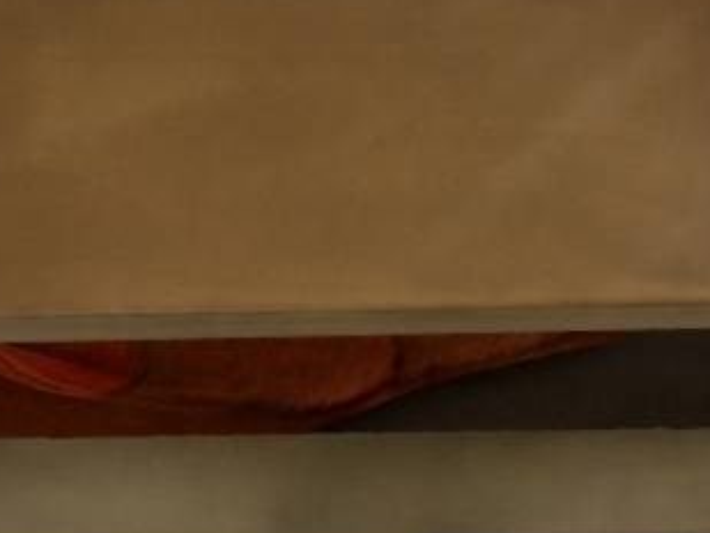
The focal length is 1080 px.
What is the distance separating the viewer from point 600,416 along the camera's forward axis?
0.352 meters

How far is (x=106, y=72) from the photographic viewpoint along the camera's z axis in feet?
0.450

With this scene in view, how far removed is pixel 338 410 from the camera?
13.30 inches

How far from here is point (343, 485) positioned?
0.172 metres

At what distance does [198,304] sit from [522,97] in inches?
1.89

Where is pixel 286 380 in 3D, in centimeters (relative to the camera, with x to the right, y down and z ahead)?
(-1.9, 3.2, 30.1)

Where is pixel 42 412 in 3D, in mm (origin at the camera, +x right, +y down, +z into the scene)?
(-93, 44, 333)

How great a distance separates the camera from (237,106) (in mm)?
136

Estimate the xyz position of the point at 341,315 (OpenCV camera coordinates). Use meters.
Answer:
(-0.002, 0.006, 0.134)

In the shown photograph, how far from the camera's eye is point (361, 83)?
0.137m

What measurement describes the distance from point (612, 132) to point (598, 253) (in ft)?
0.053

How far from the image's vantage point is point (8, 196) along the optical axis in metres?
0.134

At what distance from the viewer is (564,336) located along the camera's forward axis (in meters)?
0.346

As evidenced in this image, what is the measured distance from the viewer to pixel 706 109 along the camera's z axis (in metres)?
0.136
